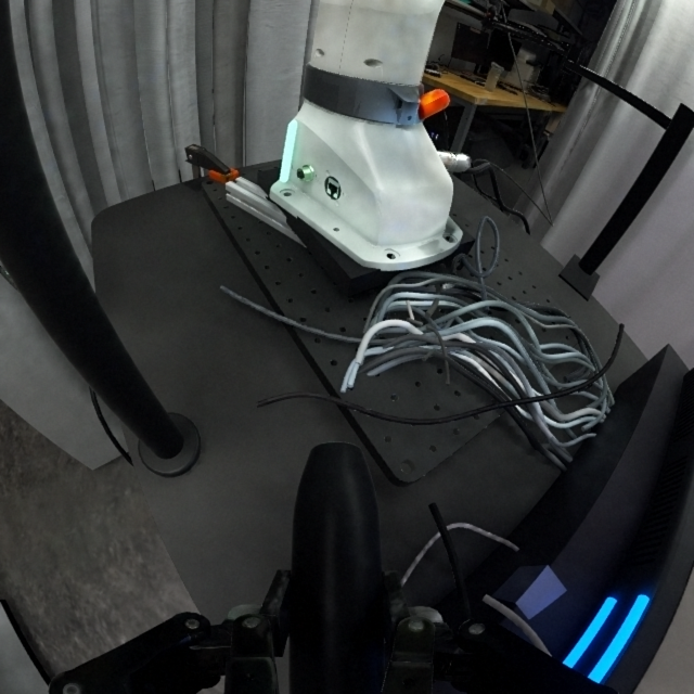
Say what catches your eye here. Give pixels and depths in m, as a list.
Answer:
- black cylinder [325,658]: 0.088 m

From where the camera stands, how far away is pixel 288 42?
60.2 cm

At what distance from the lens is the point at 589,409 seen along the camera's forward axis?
27.5 cm

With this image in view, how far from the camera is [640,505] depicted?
6.17 inches

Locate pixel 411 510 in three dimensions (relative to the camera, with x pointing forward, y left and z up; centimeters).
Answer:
(23.5, -4.8, -12.1)

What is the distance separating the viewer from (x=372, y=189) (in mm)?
266

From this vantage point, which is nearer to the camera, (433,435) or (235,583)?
(235,583)

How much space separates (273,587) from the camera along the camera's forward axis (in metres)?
0.109

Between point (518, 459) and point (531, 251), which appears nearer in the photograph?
point (518, 459)

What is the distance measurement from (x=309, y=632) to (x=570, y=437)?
0.968ft

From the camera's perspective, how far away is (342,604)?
102 millimetres

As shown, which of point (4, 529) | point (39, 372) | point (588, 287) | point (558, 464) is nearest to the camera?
point (558, 464)

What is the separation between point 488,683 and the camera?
0.214 feet

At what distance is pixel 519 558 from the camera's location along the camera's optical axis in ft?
0.562

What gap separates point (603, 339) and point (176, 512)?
1.695 feet

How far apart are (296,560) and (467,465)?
0.608 feet

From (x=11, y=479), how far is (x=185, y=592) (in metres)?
0.799

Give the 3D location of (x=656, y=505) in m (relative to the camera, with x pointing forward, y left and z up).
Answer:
(0.143, -0.201, -0.103)
